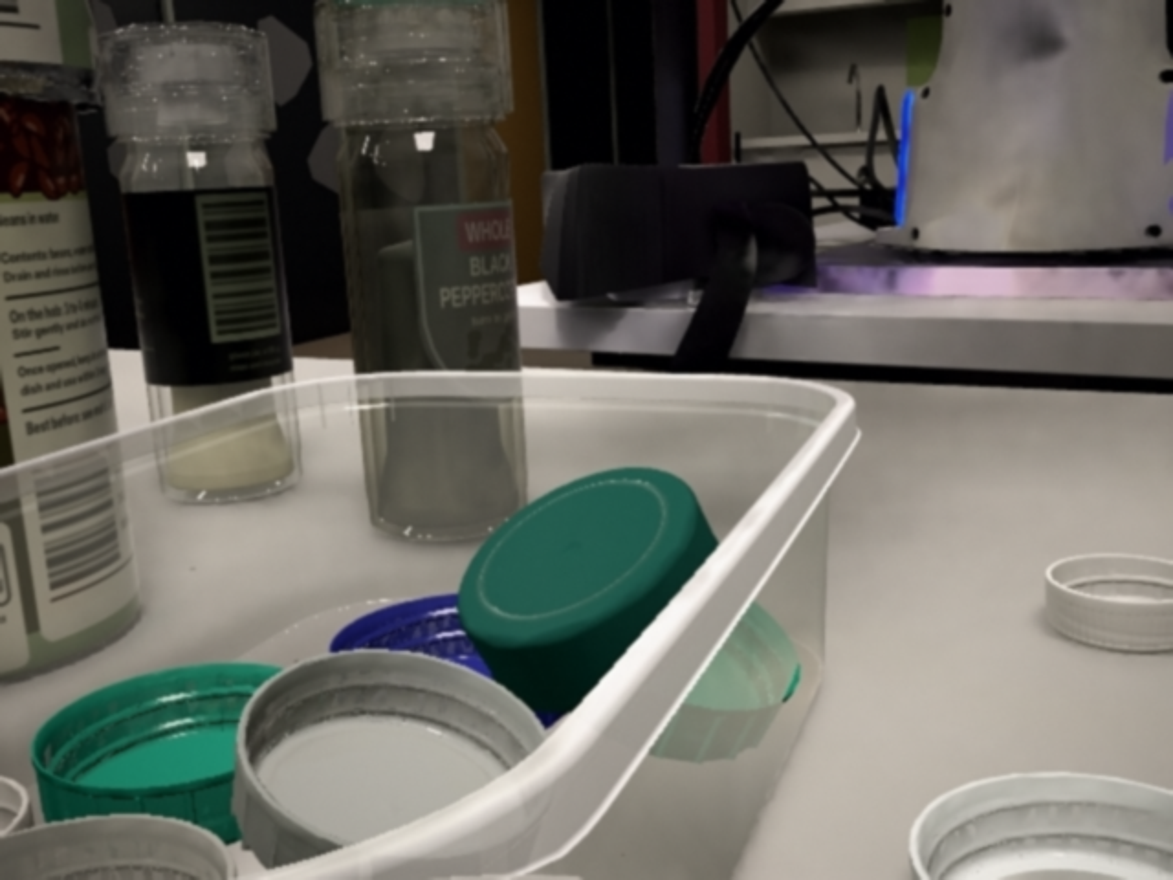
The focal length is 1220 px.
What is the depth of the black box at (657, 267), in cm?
66.1
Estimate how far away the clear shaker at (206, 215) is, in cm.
33.5
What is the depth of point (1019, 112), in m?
0.62
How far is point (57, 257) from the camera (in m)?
0.23
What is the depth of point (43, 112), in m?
0.23
